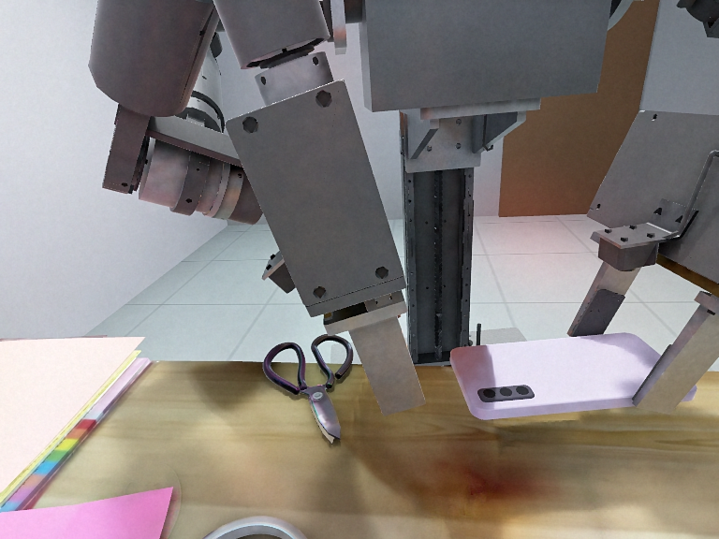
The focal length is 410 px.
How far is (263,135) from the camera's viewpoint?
0.461 feet

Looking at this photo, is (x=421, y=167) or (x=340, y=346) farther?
(x=340, y=346)

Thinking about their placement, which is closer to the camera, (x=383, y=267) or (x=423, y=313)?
(x=383, y=267)

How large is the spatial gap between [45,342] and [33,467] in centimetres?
21.0

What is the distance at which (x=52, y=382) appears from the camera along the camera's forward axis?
409mm

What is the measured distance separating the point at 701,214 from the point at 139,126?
37.7cm

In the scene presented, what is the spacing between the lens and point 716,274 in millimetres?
214

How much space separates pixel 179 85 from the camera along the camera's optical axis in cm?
28.1

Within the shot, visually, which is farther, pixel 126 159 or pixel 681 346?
pixel 126 159

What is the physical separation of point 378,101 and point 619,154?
11.36 inches

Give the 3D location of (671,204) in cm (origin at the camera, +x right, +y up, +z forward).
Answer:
(19.1, 4.0, 24.9)

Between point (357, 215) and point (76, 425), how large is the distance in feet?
1.192

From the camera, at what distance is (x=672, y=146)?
0.260 m

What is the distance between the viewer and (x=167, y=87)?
0.276m

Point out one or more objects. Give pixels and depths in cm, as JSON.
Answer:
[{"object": "light purple phone", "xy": [604, 356], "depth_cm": 29.7}, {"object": "purple-black scissors", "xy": [324, 407], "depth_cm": 35.7}, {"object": "pale yellow strip", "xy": [91, 400], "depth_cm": 38.7}]

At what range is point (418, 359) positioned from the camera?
98.8 cm

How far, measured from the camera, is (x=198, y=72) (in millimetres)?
289

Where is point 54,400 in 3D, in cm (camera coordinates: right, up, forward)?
(-28.9, -12.4, 38.5)
